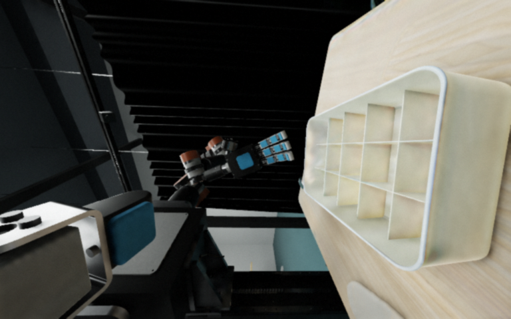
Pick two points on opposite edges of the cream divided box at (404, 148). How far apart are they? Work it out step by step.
Real span ≈ 20.3 cm
Endpoints: (386, 259), (418, 67)
Apparent span = √((418 − 386)² + (259 − 67)²) = 195 px
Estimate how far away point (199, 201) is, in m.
0.892
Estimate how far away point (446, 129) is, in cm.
12.6
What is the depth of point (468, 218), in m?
0.136
